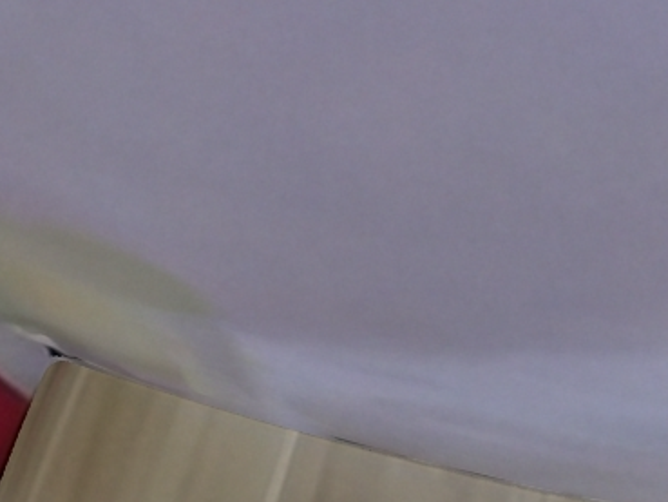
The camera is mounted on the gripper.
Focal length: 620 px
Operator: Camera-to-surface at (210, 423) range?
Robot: 0.326 m.
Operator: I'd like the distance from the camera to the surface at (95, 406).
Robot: 0.333 m.
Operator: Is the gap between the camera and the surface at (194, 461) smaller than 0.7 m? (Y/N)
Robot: Y.
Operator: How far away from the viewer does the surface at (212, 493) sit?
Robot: 0.304 m.
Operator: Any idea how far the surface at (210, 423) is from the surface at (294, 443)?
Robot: 0.048 m.
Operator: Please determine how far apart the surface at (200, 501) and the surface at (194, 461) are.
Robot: 0.022 m.
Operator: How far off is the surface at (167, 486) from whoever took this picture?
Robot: 0.307 m.
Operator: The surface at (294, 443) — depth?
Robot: 0.319 m.
